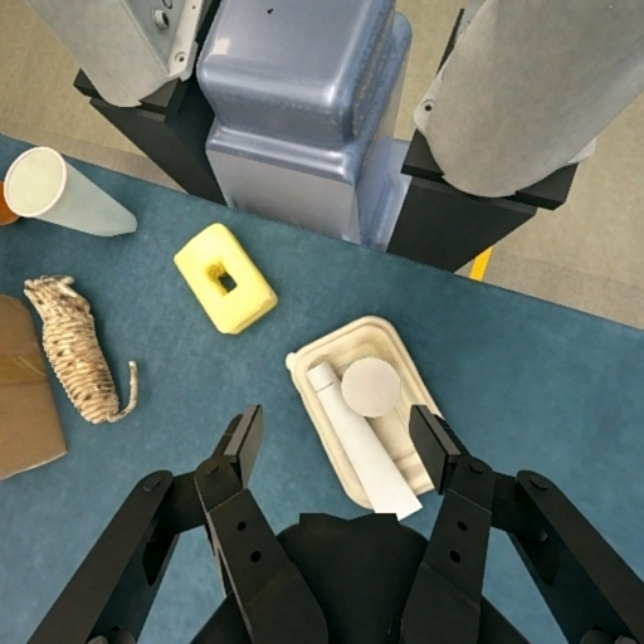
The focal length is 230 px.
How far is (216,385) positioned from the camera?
0.283m

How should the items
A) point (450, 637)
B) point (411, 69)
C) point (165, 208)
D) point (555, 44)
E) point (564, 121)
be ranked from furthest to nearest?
point (411, 69) → point (165, 208) → point (564, 121) → point (555, 44) → point (450, 637)

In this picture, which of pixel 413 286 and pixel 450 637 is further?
pixel 413 286

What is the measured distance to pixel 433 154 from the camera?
26.0 cm

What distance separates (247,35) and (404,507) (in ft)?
1.871

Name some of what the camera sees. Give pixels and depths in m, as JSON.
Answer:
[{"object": "white paper cup", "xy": [35, 170], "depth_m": 0.251}, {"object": "yellow foam block", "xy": [213, 293], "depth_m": 0.259}, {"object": "white tube", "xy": [354, 434], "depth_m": 0.227}]

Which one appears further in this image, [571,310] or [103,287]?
[103,287]

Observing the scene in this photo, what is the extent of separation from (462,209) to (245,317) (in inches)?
11.48

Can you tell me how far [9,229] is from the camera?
0.350 metres

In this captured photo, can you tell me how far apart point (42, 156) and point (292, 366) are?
34.5 centimetres

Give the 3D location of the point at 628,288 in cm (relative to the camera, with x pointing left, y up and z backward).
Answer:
(-117.4, 12.8, -88.7)

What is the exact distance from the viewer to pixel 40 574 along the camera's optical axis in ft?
0.952

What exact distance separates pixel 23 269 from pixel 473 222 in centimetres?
63.8

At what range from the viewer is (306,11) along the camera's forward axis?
281mm

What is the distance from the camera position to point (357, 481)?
242 mm

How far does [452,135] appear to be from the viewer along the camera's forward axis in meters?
0.231

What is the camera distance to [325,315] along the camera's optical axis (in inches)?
10.75

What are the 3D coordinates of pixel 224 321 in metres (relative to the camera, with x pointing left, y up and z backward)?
(0.107, 0.001, -0.254)
